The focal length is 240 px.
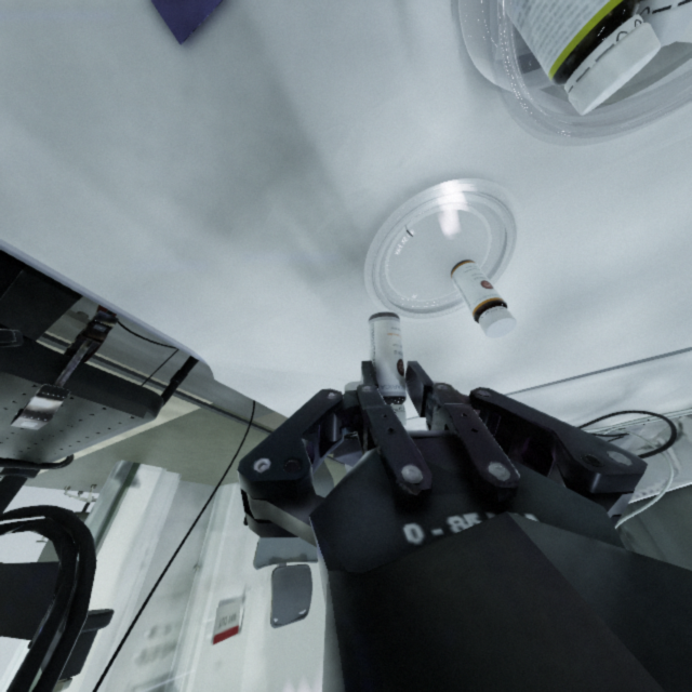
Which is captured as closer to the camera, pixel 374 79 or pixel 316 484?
pixel 374 79

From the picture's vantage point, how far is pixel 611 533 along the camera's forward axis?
0.062 metres

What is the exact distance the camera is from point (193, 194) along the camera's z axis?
0.563 feet

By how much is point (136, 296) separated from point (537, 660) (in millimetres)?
320

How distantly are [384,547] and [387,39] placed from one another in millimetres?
216

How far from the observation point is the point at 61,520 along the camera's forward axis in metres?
0.091

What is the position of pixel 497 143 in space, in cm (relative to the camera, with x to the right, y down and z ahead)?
(10.0, -13.4, 15.8)

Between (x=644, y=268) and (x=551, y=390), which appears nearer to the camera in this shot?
(x=644, y=268)

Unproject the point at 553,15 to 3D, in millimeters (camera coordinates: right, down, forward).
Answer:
(74, -118, 86)

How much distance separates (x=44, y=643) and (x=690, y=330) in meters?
0.600

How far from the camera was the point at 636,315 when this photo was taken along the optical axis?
290mm

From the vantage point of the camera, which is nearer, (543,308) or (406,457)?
(406,457)

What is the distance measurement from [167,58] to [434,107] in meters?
0.147

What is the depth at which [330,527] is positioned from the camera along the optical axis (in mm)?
63

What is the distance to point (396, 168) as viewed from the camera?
16.5cm

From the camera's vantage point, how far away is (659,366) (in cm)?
38.3

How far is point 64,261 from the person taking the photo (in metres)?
0.205
